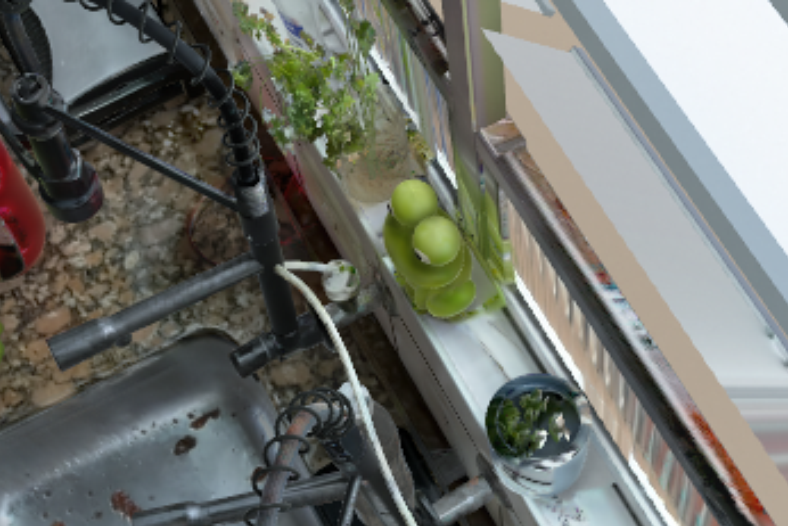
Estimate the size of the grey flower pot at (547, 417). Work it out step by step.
Actual size: about 9.2 cm
Edge pixels: (538, 373), (538, 498)
Size in pixels = 498 - 373 = 125 px
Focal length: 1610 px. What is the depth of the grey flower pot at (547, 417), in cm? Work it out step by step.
Distance from the camera = focal length * actual size / size in pixels = 1610 * 9.2 / 125 = 118.5 cm
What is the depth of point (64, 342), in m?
1.17
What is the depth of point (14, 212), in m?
1.52
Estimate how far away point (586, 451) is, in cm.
116.2
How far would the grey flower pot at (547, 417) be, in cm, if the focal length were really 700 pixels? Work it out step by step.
Distance from the camera = focal length * actual size / size in pixels = 700 * 9.2 / 125 = 51.5 cm
